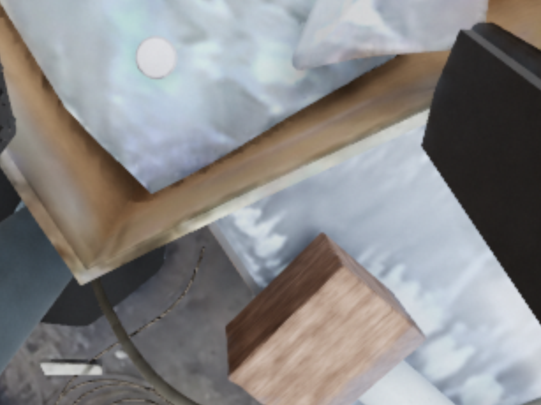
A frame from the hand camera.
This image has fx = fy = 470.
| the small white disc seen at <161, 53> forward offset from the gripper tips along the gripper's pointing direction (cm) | 9.2 |
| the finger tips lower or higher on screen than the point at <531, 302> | higher |
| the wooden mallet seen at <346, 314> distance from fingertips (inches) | 7.5 |
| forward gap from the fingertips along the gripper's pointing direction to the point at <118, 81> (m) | 0.092 |
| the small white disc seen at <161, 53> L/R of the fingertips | left |
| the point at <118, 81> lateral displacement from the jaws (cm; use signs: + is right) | -4.1 |
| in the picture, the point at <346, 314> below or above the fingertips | below |
